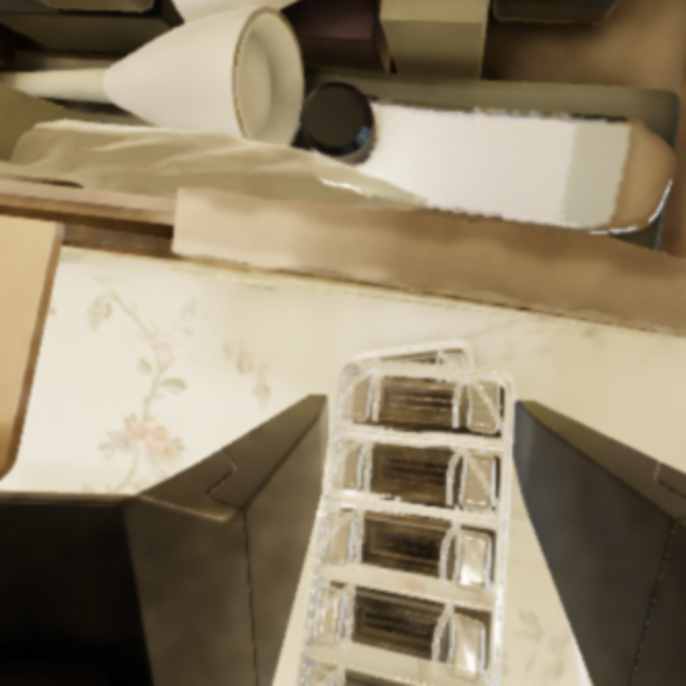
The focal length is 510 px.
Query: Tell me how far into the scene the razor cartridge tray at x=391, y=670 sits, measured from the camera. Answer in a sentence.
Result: Seen from the camera, the razor cartridge tray at x=391, y=670 lies at a depth of 9.5cm.
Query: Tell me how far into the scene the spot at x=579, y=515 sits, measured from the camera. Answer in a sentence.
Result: Seen from the camera, the spot at x=579, y=515 lies at a depth of 7.6cm.
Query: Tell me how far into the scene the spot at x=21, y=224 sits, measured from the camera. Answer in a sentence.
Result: Seen from the camera, the spot at x=21, y=224 lies at a depth of 7.6cm.
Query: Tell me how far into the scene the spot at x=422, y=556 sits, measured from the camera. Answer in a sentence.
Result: Seen from the camera, the spot at x=422, y=556 lies at a depth of 10.4cm.
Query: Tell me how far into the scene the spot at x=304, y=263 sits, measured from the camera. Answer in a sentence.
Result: Seen from the camera, the spot at x=304, y=263 lies at a depth of 6.5cm.
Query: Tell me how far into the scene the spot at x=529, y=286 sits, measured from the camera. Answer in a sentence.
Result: Seen from the camera, the spot at x=529, y=286 lies at a depth of 6.0cm.
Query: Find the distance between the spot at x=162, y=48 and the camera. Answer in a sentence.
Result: The spot at x=162, y=48 lies at roughly 11.9cm from the camera.
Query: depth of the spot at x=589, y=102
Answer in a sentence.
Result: In this image, the depth of the spot at x=589, y=102 is roughly 13.0cm.
